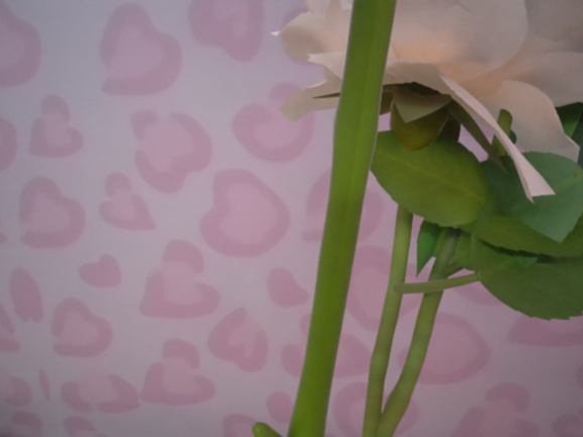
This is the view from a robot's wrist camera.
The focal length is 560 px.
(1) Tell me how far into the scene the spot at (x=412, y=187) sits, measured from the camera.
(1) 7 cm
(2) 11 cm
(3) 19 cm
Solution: (2) 11 cm
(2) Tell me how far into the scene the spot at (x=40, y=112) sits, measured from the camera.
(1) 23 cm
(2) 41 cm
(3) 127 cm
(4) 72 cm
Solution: (2) 41 cm
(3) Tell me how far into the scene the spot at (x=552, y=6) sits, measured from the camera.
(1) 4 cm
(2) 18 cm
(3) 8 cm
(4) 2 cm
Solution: (3) 8 cm
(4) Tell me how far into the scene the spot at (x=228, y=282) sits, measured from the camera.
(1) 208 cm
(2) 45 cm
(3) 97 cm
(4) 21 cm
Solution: (2) 45 cm
